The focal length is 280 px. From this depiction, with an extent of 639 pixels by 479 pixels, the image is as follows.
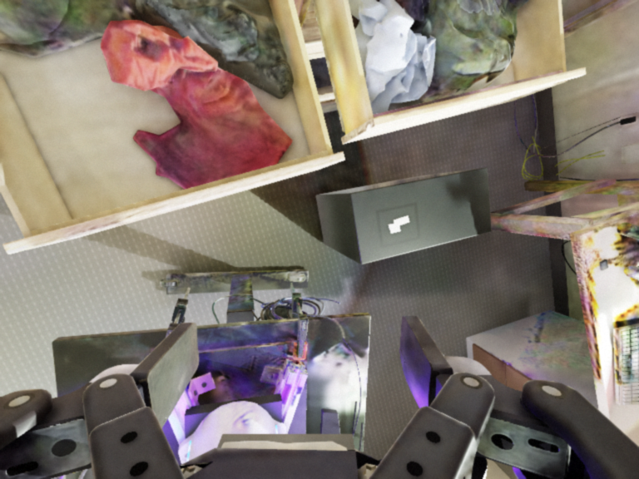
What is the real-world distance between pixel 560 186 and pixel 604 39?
65.3cm

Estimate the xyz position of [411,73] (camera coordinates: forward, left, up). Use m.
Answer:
(0.643, -0.211, 0.381)

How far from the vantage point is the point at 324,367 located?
0.631 metres

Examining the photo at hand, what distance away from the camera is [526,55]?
816mm

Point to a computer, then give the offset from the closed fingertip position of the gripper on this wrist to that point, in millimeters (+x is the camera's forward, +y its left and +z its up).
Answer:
(369, 219), offset (779, -170, 108)

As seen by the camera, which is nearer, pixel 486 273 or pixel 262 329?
pixel 262 329

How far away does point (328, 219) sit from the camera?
1.192 meters

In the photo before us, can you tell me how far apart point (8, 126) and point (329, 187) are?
103.4 cm

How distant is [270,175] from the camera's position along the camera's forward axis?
0.550 meters

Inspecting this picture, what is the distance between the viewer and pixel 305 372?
0.563 m

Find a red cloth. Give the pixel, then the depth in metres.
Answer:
(201, 145), 0.625 metres

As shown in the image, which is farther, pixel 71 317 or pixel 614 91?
pixel 614 91

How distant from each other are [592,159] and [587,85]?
35.7 centimetres

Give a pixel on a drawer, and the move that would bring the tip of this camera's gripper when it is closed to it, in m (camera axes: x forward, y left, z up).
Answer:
[526, 66], offset (0.686, -0.616, 0.553)

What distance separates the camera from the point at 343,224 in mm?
1019

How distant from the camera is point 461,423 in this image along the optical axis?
6.1cm

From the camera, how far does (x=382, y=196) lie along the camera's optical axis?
919mm

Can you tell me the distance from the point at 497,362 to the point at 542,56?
1.373m

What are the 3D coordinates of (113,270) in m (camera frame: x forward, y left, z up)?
(1.153, 0.847, -0.128)

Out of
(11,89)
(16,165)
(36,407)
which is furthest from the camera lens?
(11,89)
